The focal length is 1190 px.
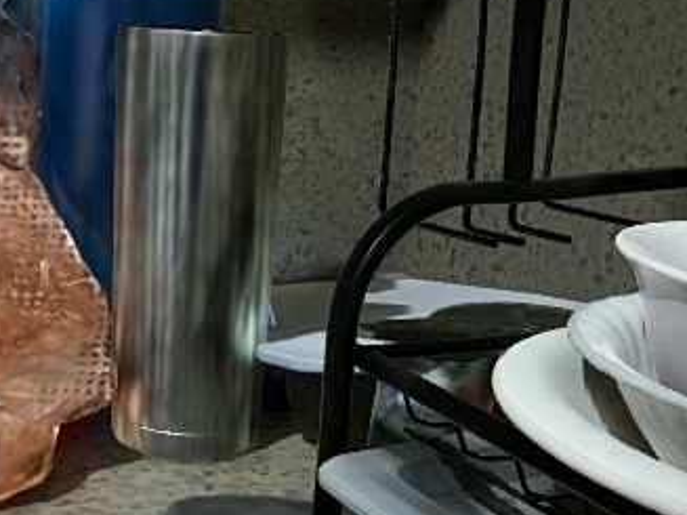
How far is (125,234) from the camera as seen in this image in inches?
20.09

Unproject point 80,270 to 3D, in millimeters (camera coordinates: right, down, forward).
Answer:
(-123, 6, 549)

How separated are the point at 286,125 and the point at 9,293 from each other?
36.8cm

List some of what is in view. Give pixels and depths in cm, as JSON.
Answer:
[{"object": "steel tumbler", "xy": [206, 324], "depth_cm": 50.7}]

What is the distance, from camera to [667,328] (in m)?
0.342

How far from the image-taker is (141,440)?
1.709 ft

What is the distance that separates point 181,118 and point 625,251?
0.683ft

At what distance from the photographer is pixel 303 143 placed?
0.874 m

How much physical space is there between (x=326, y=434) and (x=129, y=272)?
0.471 ft

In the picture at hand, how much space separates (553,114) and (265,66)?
0.131 m

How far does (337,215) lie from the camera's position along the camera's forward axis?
89.9 cm

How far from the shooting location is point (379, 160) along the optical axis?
2.972 ft

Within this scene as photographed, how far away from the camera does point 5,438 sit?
46.3cm

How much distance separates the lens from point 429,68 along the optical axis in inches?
35.16

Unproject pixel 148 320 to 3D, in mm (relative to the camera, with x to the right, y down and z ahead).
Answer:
(-84, 27, 508)

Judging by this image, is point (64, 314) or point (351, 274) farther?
point (64, 314)

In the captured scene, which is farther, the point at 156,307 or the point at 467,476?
the point at 156,307

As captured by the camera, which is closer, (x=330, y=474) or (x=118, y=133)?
(x=330, y=474)
